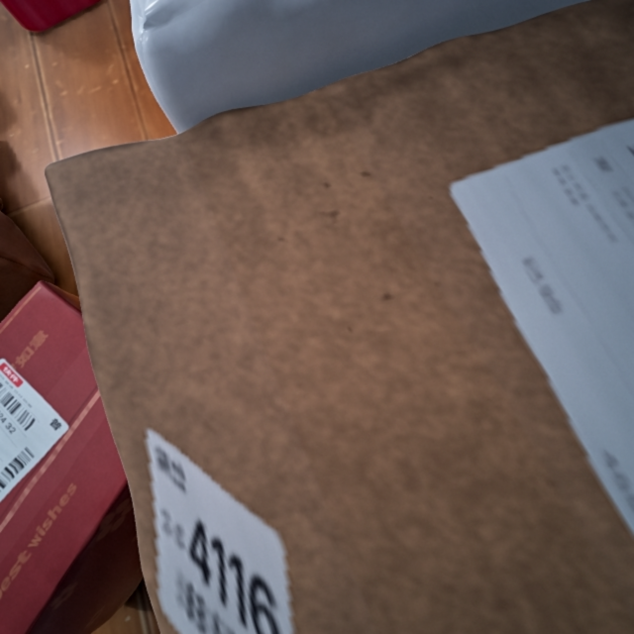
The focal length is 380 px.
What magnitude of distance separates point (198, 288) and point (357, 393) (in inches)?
2.46

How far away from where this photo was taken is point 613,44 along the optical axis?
0.128m

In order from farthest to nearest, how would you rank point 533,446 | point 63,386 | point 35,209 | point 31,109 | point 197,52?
point 31,109
point 35,209
point 63,386
point 197,52
point 533,446

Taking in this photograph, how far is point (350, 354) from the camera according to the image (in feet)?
0.375

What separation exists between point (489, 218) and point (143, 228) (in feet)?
0.384

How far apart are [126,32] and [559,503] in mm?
875

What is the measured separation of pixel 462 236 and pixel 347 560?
0.327ft

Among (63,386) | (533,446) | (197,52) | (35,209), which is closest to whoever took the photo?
(533,446)

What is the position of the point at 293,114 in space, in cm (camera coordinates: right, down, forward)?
(-0.8, -7.4, 13.8)

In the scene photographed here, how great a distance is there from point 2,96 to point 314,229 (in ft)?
2.749

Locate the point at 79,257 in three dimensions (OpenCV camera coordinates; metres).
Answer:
(-0.084, -0.021, 0.134)

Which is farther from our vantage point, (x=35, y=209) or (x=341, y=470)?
(x=35, y=209)

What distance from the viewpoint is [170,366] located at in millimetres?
121

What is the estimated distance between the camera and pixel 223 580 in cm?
10.4

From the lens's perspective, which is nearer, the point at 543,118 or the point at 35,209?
the point at 543,118

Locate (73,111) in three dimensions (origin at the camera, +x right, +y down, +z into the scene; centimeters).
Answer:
(-40.5, -34.2, 62.9)

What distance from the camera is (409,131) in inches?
5.11

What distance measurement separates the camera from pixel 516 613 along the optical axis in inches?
3.73

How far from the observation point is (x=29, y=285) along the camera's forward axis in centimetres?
51.4

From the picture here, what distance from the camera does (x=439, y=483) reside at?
103 millimetres

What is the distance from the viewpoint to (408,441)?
107mm

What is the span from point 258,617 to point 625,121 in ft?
0.607
